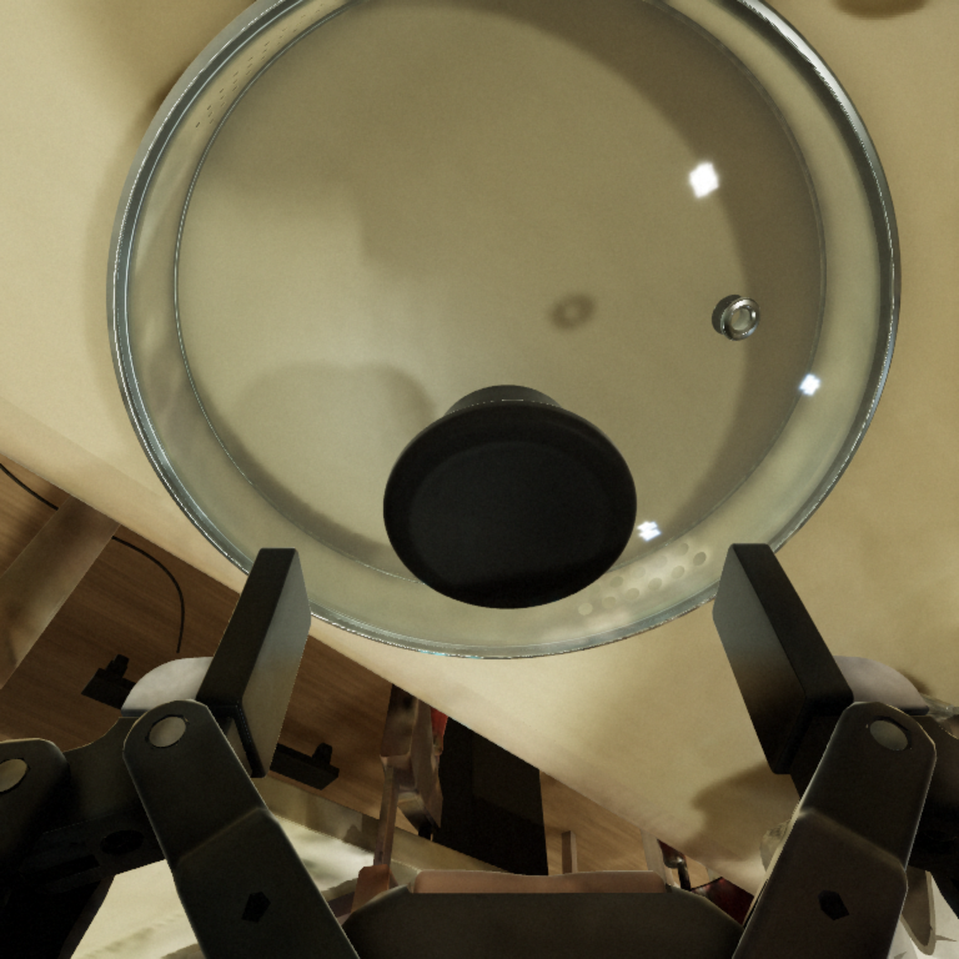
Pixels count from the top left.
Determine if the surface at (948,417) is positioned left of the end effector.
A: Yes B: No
B: No
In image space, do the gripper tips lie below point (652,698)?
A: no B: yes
A: no
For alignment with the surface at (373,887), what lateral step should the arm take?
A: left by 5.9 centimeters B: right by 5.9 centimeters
A: left by 5.9 centimeters
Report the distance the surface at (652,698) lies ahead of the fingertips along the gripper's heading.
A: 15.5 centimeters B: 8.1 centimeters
B: 8.1 centimeters
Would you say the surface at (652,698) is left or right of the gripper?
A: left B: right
B: right
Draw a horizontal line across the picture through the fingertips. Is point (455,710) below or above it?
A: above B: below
B: below
